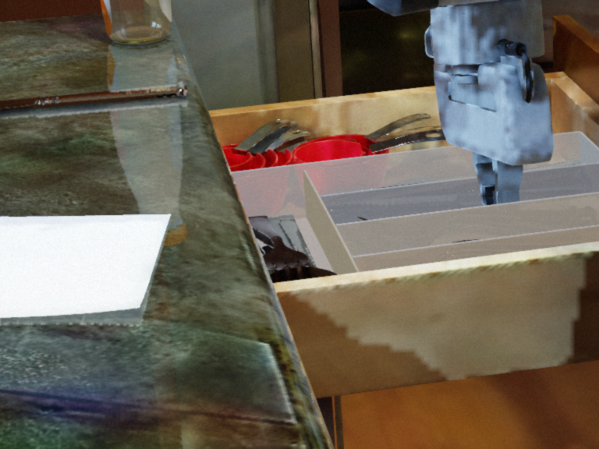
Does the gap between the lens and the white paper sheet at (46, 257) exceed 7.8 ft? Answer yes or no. no
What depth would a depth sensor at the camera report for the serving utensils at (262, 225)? 5.0 ft
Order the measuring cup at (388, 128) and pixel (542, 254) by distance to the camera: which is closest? pixel (542, 254)
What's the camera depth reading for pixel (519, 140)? 4.6 ft
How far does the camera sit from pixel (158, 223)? 3.9 ft
